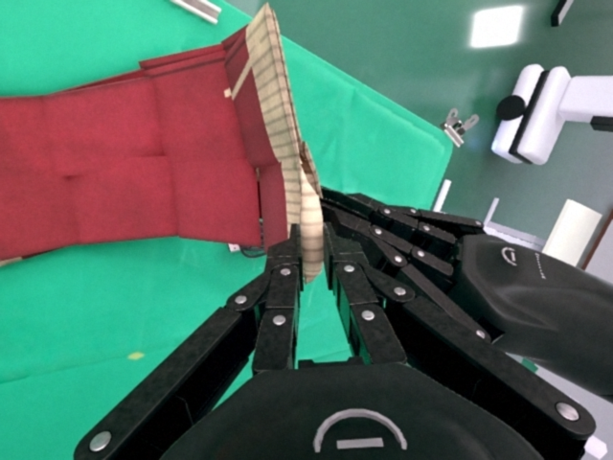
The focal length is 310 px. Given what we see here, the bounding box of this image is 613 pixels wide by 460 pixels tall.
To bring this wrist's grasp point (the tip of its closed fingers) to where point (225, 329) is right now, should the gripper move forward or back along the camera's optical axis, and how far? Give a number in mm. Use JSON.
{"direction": "back", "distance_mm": 78}

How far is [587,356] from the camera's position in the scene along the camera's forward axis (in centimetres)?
15.2

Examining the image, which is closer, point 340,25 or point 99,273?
point 99,273

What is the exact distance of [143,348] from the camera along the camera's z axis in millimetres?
364

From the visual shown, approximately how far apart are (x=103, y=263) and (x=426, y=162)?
0.55 m

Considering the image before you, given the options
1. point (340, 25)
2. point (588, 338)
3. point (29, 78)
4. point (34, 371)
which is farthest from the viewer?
point (340, 25)

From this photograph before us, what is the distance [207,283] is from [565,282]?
349 mm

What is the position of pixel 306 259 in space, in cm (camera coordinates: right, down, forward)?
(0.0, 1.6, 16.3)

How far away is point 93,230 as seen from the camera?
274 mm

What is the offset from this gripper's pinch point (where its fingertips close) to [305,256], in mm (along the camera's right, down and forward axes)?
(-3, 12, -12)

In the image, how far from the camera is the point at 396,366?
0.254ft

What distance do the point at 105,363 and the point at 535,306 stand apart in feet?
1.33

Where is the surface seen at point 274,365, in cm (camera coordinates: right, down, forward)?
(-0.9, 3.8, 8.5)

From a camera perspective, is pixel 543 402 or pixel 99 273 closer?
pixel 543 402

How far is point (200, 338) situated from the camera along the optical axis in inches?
3.71

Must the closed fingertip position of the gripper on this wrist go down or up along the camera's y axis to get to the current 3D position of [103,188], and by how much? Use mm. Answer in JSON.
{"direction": "up", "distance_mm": 38}

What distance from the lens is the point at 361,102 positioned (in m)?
0.44

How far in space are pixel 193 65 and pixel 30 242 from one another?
0.656 feet

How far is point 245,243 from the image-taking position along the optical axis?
26.4 centimetres

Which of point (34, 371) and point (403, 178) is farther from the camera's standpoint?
point (403, 178)

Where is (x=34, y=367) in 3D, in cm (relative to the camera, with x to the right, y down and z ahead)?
(-26.7, 13.5, 29.9)

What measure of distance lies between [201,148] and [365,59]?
126.7cm

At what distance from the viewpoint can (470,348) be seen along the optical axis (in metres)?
0.09

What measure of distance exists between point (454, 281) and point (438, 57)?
1.78 m

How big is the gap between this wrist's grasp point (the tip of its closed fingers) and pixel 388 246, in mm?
46

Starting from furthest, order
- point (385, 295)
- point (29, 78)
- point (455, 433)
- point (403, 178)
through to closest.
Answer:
point (403, 178), point (29, 78), point (385, 295), point (455, 433)

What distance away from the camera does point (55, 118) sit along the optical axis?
0.24m
